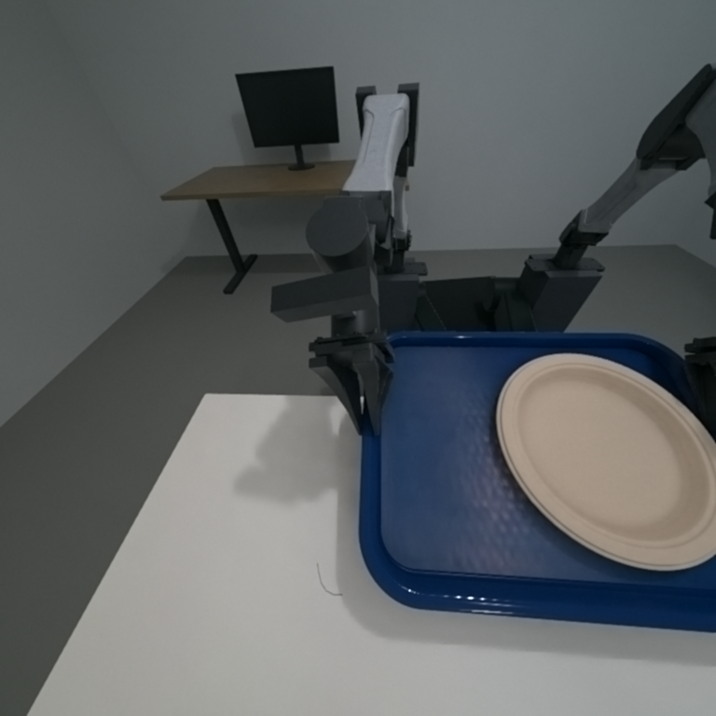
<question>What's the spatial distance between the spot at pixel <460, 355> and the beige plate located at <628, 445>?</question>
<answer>20.9 cm</answer>
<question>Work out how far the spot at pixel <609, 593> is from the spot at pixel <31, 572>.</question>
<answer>166.8 cm</answer>
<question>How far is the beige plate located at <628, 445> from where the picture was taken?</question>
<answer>30.1 cm</answer>
